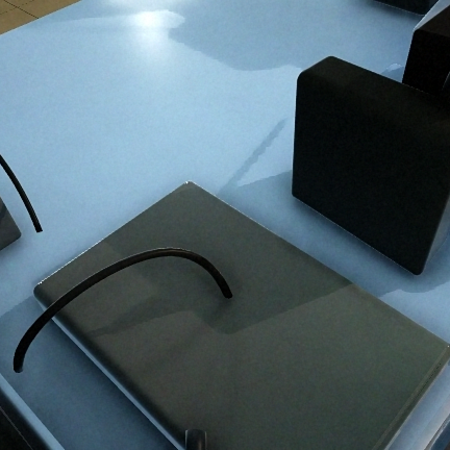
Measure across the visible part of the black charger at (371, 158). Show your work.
Actual size ≈ 8.6 cm
Edge pixels: (343, 230), (401, 83)
Apparent size = sqrt((401 - 343)^2 + (230 - 83)^2) = 158 px
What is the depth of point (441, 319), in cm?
25.0
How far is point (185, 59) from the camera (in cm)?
42.6
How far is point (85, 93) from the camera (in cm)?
40.0
